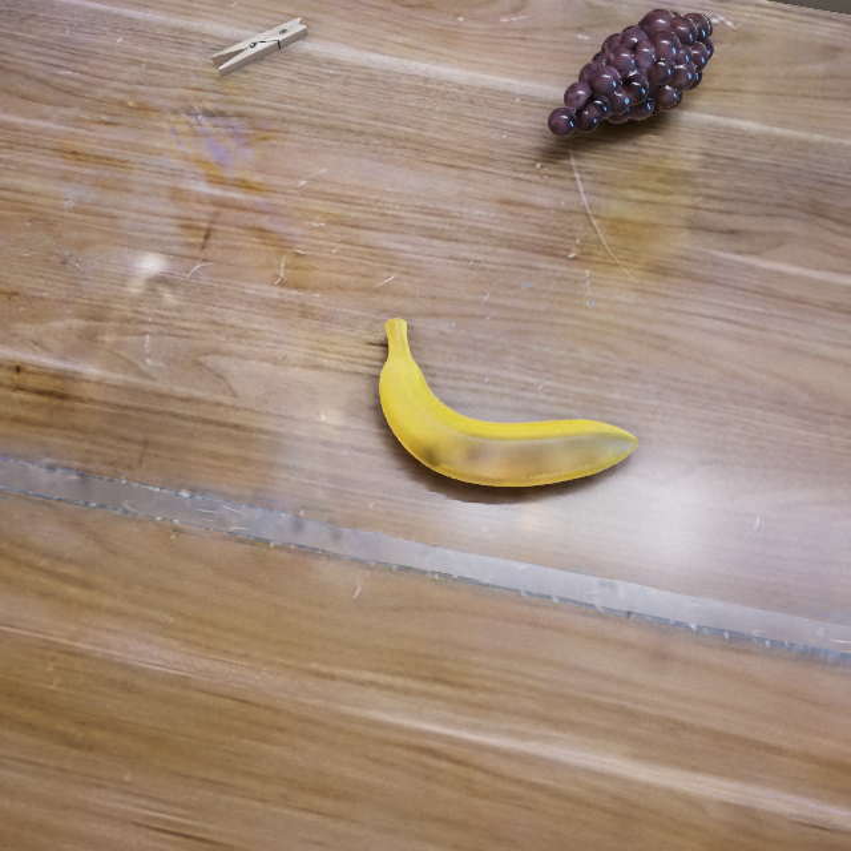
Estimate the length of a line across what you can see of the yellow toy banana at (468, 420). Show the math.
Real size ≈ 14.2 cm
Edges: (380, 376), (582, 477)
Size in the image = √((582 - 380)² + (477 - 376)²) = 226 px
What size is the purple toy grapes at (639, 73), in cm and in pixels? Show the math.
Real size ≈ 13.1 cm
Edges: (549, 128), (712, 29)
Size in the image = √((712 - 549)² + (128 - 29)²) = 191 px
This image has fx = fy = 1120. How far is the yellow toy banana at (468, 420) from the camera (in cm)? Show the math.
Distance = focal length · real size / size in the image = 1120 · 14.2 / 226 = 70.4 cm
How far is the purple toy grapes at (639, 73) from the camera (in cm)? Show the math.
Distance = focal length · real size / size in the image = 1120 · 13.1 / 191 = 76.8 cm
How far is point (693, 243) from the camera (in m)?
0.770
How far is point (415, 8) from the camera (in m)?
0.838
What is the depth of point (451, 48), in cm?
82.5
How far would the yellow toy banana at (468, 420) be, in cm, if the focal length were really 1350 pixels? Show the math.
Distance = focal length · real size / size in the image = 1350 · 14.2 / 226 = 84.8 cm
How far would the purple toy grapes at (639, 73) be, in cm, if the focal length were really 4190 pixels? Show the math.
Distance = focal length · real size / size in the image = 4190 · 13.1 / 191 = 287.4 cm
